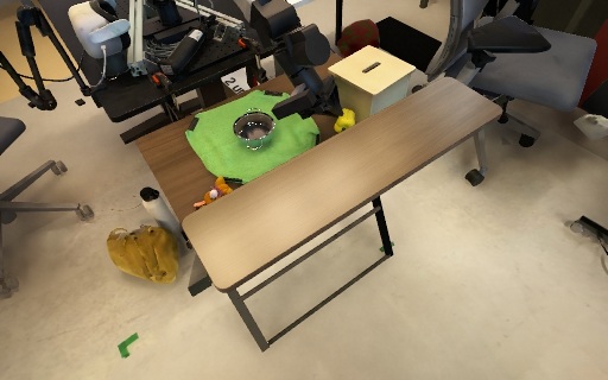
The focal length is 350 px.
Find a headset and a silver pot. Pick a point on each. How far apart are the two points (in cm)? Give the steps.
Headset: pixel (101, 26), depth: about 84.4 cm
Silver pot: pixel (246, 127), depth: about 86.7 cm
Difference across the image: about 42.5 cm
Depth difference = 86.7 - 84.4 = 2.3 cm
Straight-line distance = sqrt(difference across the image^2 + depth difference^2) = sqrt(42.5^2 + 2.3^2) = 42.6 cm
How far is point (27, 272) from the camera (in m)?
1.436
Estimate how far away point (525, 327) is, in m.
1.209
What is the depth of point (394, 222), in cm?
149.0
